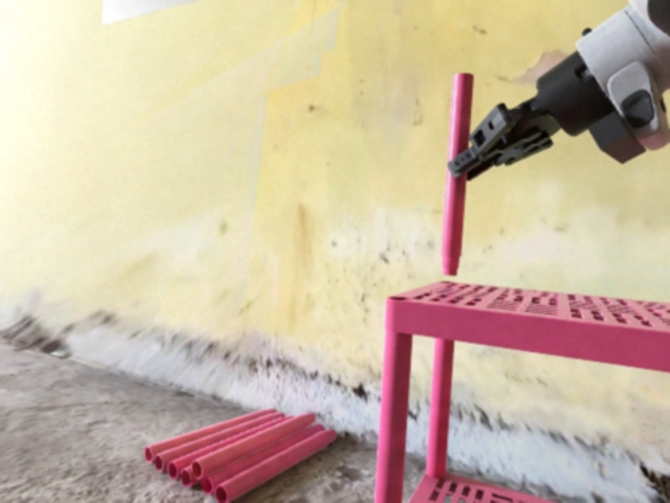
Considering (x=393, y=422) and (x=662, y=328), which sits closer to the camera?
(x=662, y=328)

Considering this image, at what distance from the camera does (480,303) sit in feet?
1.357

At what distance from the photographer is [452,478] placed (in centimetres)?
59.5

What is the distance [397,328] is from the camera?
40.3 cm

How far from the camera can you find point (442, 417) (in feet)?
1.932

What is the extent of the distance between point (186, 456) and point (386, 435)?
0.388 m

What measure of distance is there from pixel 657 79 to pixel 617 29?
5.8 cm

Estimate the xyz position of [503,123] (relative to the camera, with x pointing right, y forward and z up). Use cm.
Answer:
(17.1, 47.5, 13.0)

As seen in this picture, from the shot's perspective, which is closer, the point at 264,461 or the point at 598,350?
the point at 598,350

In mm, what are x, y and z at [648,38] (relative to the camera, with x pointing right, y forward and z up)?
(275, 410, 187)

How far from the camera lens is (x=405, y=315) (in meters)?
0.399

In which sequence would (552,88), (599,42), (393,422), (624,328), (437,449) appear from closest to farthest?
(624,328) < (393,422) < (599,42) < (552,88) < (437,449)

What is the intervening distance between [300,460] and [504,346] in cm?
46.3

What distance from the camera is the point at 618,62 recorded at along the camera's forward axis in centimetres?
42.6

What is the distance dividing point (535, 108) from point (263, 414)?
2.177ft

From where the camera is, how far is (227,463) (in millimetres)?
652

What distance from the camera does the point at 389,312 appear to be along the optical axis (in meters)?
0.407
